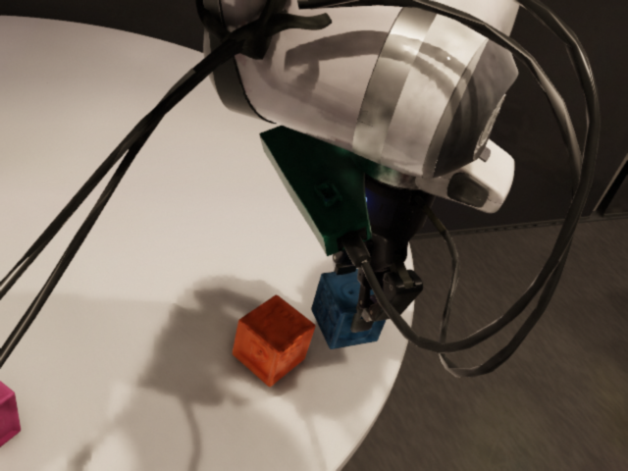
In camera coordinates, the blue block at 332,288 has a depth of 59.4 cm.
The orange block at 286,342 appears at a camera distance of 57.5 cm.
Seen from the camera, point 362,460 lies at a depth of 140.6 cm.
